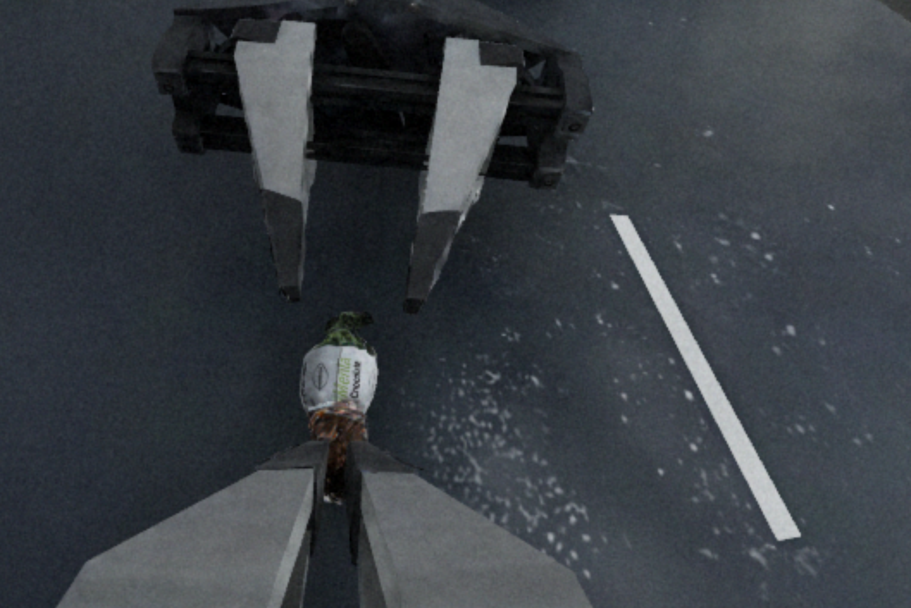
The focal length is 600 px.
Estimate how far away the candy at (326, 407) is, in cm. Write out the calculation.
Physical span: about 1.8 cm
Edge pixels: (303, 407), (368, 407)
Apparent span = 368 - 303 = 65 px
Distance = focal length * physical span / apparent span = 600 * 1.8 / 65 = 16.6 cm
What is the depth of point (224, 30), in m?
0.220
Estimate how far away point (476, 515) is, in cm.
10.1
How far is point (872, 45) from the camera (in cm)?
43.3
